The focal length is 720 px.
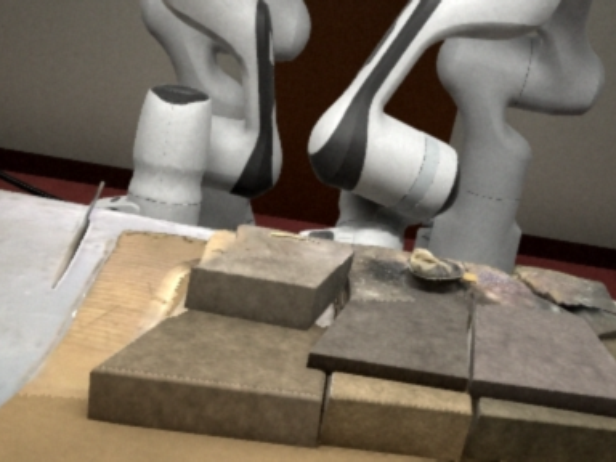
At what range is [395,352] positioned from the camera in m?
0.491

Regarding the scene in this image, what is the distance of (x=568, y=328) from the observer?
0.565 meters

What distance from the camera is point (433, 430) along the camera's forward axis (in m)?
0.466

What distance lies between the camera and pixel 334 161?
775 mm

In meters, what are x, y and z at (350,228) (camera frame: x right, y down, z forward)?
(0.050, -0.003, 0.852)

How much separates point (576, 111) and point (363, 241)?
47.4 centimetres

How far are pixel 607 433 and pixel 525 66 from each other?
70.9 centimetres

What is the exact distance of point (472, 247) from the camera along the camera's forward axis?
1158mm

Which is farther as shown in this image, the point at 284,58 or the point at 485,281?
the point at 284,58

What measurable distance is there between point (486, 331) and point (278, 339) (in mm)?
158

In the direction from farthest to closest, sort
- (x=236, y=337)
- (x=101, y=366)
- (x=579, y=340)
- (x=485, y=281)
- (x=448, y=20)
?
(x=448, y=20)
(x=485, y=281)
(x=579, y=340)
(x=236, y=337)
(x=101, y=366)

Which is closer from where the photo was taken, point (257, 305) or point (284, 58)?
point (257, 305)

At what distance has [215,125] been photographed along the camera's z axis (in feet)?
3.015

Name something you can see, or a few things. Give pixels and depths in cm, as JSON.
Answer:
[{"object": "grey-brown block", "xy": [300, 278], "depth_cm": 52.2}, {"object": "long grey rod", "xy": [58, 273], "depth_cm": 61.2}]

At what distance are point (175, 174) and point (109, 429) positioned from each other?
0.430 m

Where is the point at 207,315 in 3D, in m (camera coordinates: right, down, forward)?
(-0.072, 0.060, 0.515)

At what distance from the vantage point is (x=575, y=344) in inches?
21.37

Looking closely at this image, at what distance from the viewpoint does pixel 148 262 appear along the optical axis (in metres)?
0.647
